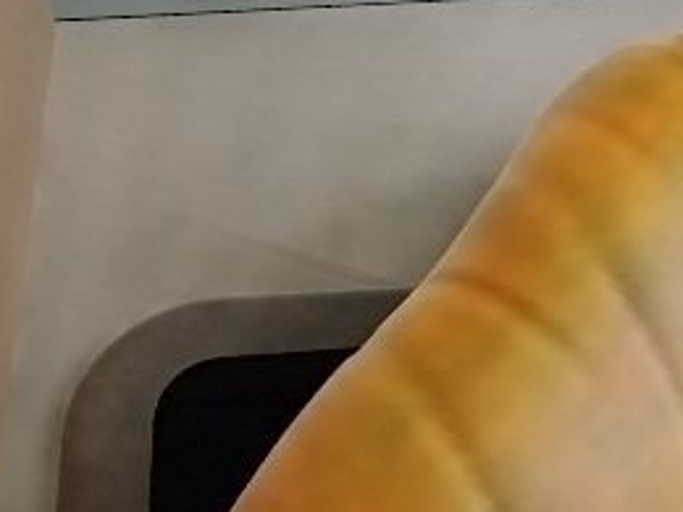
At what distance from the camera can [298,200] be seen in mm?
181

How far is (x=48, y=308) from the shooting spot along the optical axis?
0.576ft

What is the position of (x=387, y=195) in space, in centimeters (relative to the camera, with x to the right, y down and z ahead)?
(0.4, -0.5, 18.1)

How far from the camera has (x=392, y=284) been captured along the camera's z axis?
0.17 m

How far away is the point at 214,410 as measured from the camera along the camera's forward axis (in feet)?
0.53

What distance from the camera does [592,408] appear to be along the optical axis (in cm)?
12.8

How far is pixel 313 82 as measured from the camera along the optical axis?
19.0 cm

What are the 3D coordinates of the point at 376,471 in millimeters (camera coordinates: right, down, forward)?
(2, 13, 125)

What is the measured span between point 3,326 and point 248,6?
0.145 feet

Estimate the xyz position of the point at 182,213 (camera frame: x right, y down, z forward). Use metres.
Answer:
(-0.014, -0.004, 0.181)

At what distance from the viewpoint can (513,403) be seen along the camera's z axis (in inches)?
5.02

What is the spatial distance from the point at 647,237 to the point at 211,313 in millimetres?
45

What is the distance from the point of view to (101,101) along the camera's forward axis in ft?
0.63

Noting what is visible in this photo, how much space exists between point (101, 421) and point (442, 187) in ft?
0.13

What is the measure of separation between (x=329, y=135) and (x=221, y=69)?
14 mm

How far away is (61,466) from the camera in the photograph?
0.530 feet
